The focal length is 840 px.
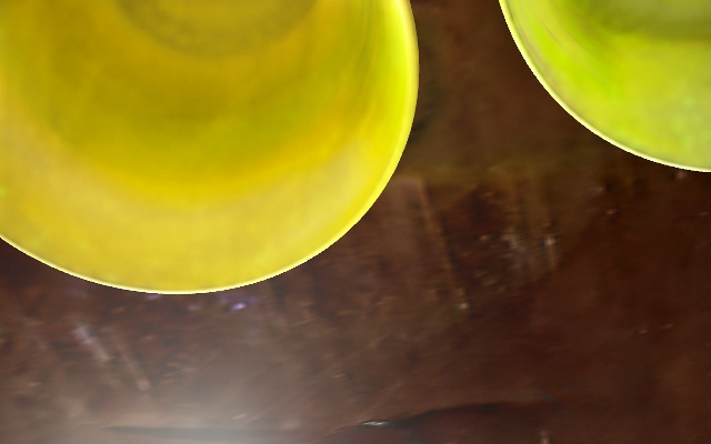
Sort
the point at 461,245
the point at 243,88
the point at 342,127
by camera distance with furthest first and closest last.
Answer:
the point at 461,245 > the point at 243,88 > the point at 342,127

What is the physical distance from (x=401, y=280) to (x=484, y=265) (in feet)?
0.082

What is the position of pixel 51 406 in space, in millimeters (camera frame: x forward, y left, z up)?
(272, 98, -60)

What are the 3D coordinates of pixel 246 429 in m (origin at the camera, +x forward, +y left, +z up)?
(0.281, 0.036, -0.069)

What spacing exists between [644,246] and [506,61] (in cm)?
7.5

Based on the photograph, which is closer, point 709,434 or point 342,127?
point 342,127

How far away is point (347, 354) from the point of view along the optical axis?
0.265 m

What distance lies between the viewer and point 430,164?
0.229 meters

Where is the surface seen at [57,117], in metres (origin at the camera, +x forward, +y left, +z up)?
(0.160, 0.057, 0.020)

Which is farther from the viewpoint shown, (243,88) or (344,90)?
(243,88)

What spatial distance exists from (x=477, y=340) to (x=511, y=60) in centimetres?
9.3

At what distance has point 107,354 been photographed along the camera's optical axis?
0.261 metres

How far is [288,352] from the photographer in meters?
0.264

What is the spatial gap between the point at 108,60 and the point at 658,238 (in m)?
0.160

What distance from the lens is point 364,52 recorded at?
156 millimetres

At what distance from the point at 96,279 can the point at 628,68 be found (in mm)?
128

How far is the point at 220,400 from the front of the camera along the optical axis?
27.4 centimetres

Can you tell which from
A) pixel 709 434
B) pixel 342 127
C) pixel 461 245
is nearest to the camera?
pixel 342 127

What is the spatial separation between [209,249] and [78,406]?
5.84 inches

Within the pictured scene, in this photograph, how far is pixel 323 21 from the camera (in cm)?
18.8

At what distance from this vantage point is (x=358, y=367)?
0.269m

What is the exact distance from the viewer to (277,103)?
0.595 ft

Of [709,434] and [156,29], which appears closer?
[156,29]
